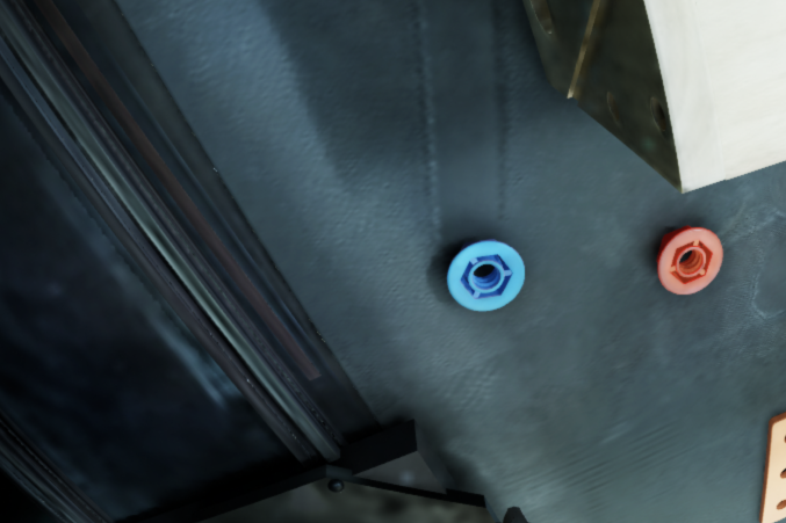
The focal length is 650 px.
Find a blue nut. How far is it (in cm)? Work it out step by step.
Position in the image: (502, 285)
Edge pixels: (447, 274), (524, 274)
Size in pixels = 524 - 447 = 77 px
True size ~ 3.4 cm
Depth = focal length * true size / size in pixels = 650 * 3.4 / 77 = 28.7 cm
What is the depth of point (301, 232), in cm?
28.0
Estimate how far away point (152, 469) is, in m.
0.36
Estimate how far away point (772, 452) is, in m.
0.35
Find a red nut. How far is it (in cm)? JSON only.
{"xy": [682, 282], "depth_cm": 27.9}
